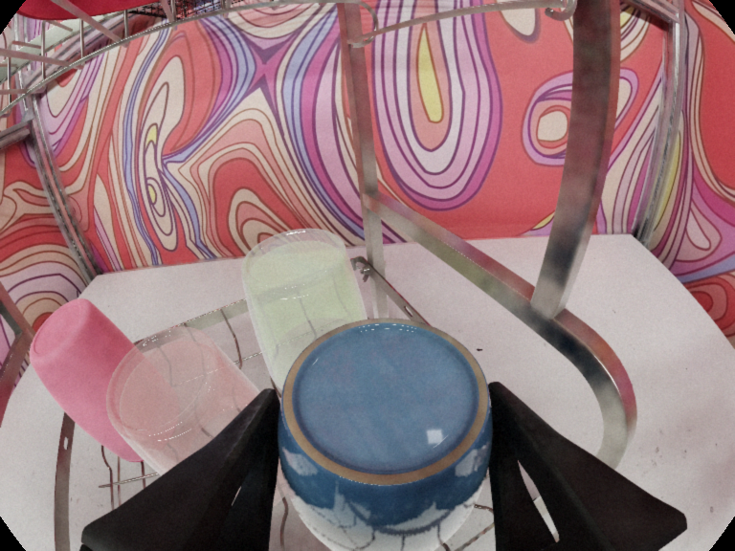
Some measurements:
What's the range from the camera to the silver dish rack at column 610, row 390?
Approximately 7.9 centimetres
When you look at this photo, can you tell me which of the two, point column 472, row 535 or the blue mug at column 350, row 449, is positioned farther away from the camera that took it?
Point column 472, row 535
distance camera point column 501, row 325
Approximately 29.6 centimetres
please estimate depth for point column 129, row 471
Approximately 17.7 centimetres
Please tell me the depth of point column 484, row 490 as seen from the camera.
Approximately 16.9 centimetres
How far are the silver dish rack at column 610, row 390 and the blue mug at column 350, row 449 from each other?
Approximately 9.4 centimetres
